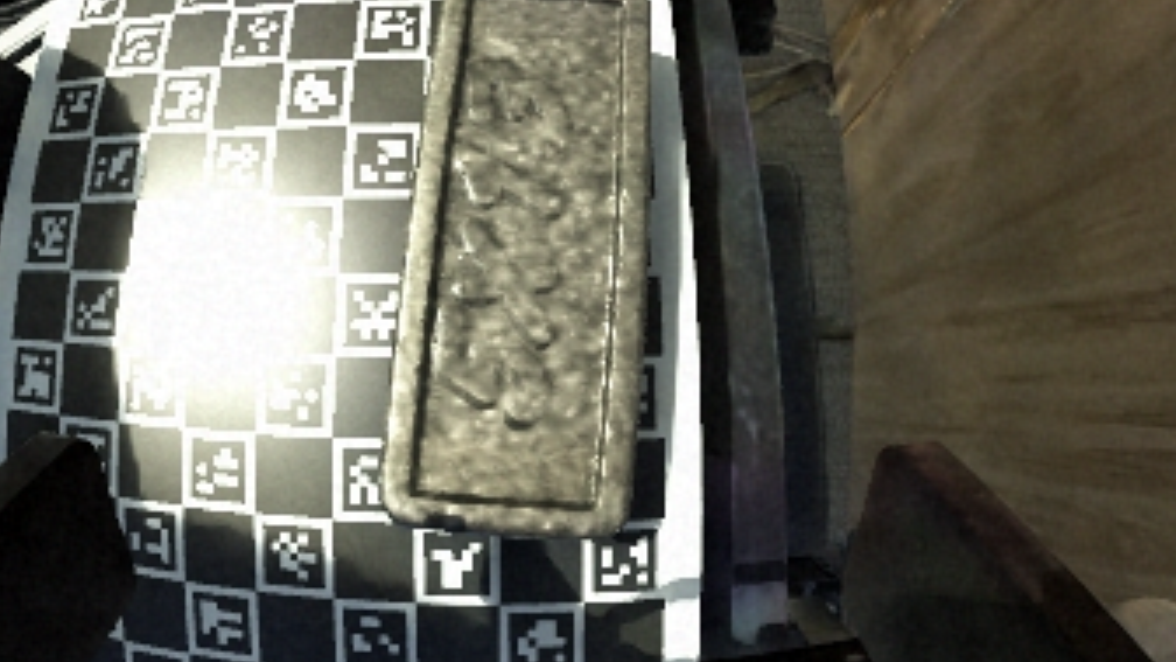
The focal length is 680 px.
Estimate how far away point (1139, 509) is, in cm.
30.1
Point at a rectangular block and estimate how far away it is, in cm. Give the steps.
Position in the image: (561, 271)
Opposite edges: (402, 244), (646, 266)
Size in the image = sqrt((646 - 402)**2 + (266 - 244)**2) = 245 px
True size ~ 5.0 cm
Depth = focal length * true size / size in the image = 680 * 5.0 / 245 = 13.9 cm
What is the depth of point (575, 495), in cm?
12.9
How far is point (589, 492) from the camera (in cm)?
12.9
